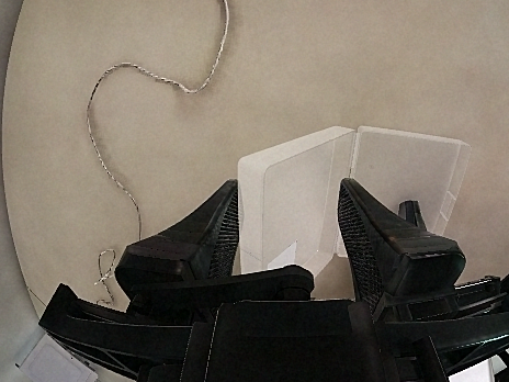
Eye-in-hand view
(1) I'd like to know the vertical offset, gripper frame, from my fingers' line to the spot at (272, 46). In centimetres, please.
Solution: Looks like 6.6 cm up.
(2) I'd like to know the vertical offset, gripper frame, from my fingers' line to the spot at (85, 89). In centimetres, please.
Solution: Looks like 4.7 cm up.
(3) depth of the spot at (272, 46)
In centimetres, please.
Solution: About 16.6 cm.
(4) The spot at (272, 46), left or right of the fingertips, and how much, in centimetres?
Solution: For the spot at (272, 46): 1.2 cm to the left.
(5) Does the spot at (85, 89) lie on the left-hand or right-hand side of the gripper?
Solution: My answer: left.
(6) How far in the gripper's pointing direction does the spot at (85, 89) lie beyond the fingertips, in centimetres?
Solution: The spot at (85, 89): 9.8 cm.
